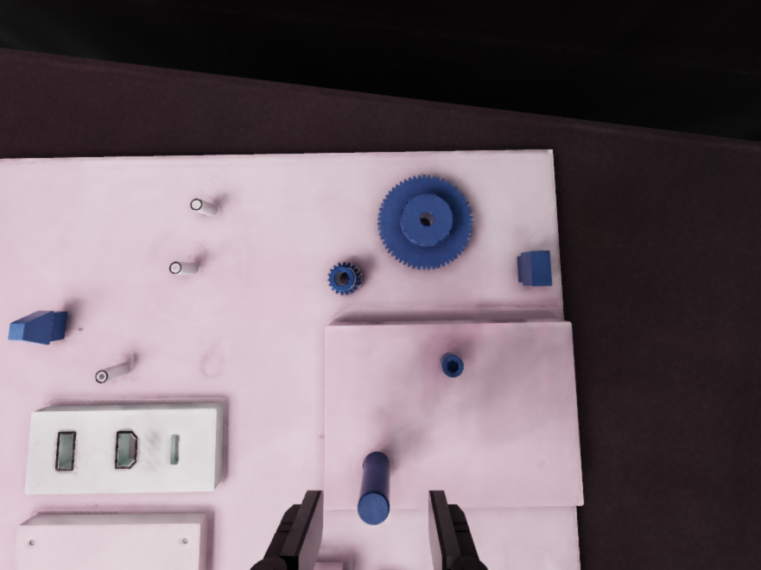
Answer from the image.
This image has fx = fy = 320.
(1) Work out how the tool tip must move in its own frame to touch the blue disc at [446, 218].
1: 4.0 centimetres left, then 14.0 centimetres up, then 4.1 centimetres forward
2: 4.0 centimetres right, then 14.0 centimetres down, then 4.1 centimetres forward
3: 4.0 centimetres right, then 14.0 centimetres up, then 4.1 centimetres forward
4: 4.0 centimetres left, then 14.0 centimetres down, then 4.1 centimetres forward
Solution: 3: 4.0 centimetres right, then 14.0 centimetres up, then 4.1 centimetres forward
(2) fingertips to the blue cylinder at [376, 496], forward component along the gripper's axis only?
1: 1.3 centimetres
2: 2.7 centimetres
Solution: 1: 1.3 centimetres
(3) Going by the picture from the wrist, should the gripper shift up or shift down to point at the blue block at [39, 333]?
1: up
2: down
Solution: 1: up
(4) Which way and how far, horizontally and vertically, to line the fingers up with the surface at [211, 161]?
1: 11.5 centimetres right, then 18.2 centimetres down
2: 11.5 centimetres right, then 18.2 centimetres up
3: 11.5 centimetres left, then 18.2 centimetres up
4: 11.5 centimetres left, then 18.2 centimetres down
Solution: 3: 11.5 centimetres left, then 18.2 centimetres up
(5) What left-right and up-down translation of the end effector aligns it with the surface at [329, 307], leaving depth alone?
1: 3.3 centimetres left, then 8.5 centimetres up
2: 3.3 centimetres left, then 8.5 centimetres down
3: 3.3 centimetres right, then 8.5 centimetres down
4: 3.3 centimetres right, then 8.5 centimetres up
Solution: 1: 3.3 centimetres left, then 8.5 centimetres up
